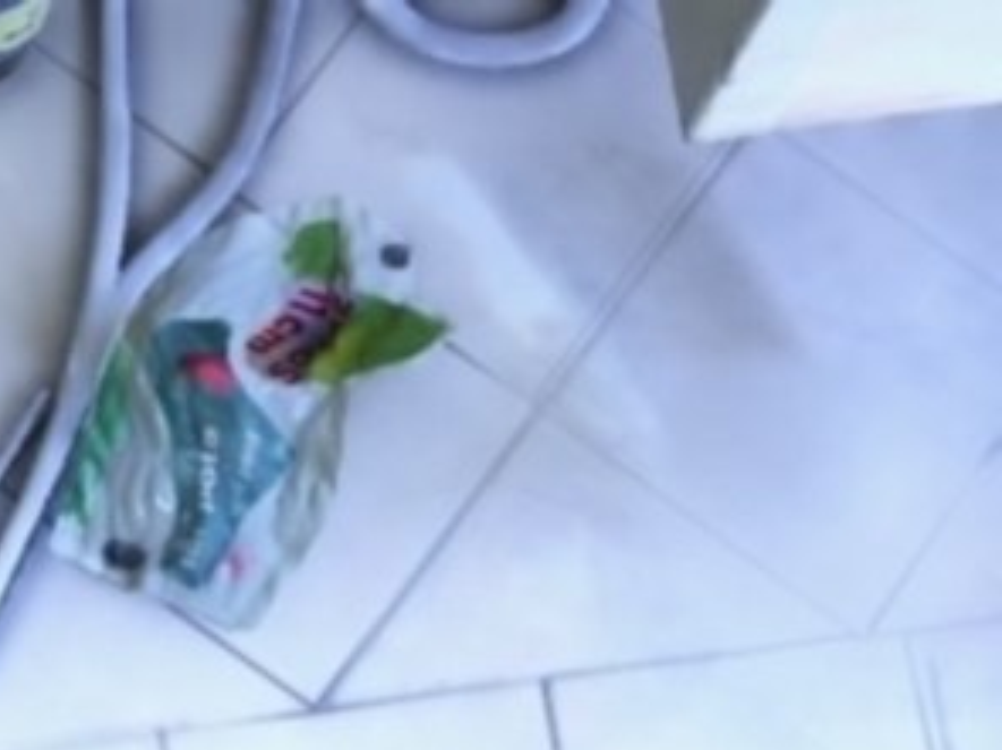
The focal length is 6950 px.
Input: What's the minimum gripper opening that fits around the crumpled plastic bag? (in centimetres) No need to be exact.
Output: 7 cm
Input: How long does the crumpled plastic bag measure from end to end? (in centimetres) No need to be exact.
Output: 12 cm
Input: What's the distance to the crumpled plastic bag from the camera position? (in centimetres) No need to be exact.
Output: 188 cm
